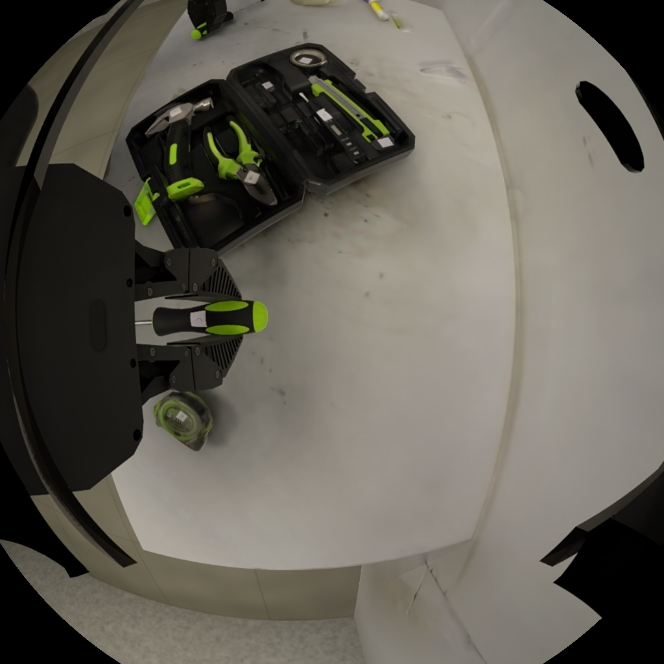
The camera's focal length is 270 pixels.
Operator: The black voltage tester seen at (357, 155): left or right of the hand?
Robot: Right
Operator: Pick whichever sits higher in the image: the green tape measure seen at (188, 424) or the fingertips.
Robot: The fingertips
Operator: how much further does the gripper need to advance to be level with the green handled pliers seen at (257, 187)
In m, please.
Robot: Approx. 0.060 m
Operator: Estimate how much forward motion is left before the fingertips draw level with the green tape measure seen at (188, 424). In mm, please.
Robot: Approx. 42 mm
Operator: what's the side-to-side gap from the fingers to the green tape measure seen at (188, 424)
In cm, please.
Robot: Left 7.4 cm
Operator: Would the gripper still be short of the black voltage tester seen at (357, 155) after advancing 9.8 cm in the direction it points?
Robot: Nope
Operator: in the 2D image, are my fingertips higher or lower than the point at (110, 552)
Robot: Higher
